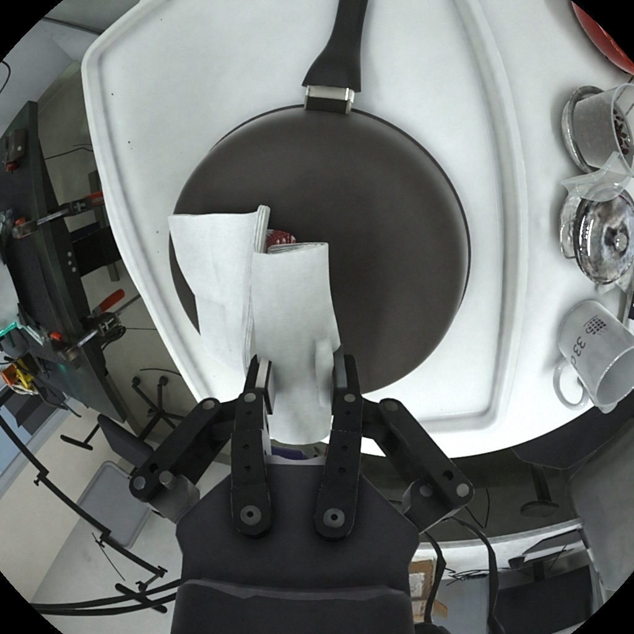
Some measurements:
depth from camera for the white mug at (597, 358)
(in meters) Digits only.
0.173
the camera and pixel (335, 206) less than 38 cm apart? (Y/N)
Y
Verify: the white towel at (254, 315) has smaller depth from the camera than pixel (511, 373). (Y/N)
Y
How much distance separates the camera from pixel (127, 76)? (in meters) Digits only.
0.198
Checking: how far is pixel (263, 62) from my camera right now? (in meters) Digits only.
0.185
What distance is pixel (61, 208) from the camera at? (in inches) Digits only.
10.9
